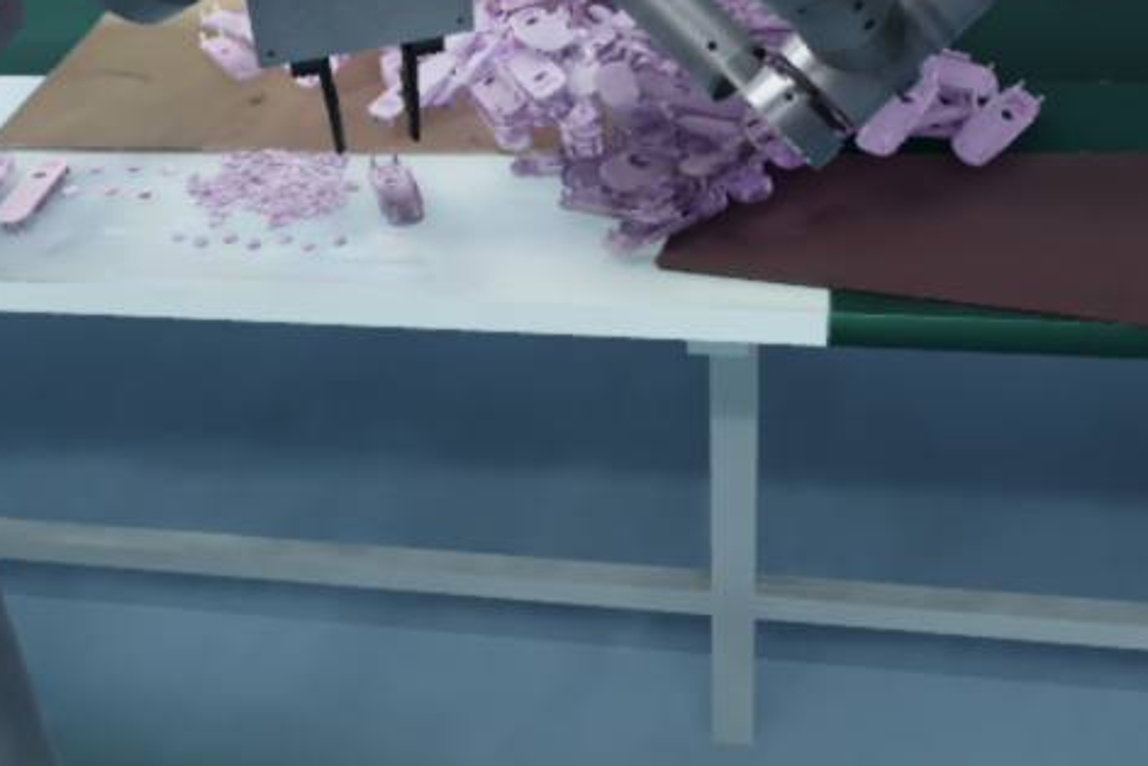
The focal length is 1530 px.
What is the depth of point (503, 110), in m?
1.144
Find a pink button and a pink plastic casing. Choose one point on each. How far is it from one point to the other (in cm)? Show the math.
Pink button: pixel (303, 191), depth ~ 113.4 cm
Pink plastic casing: pixel (398, 201), depth ~ 111.4 cm
Difference across the image ~ 7.2 cm
Depth difference = 113.4 - 111.4 = 2.0 cm
Distance = sqrt(difference across the image**2 + depth difference**2) = sqrt(7.2**2 + 2.0**2) = 7.5 cm
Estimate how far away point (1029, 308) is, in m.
0.932
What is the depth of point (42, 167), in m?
1.189
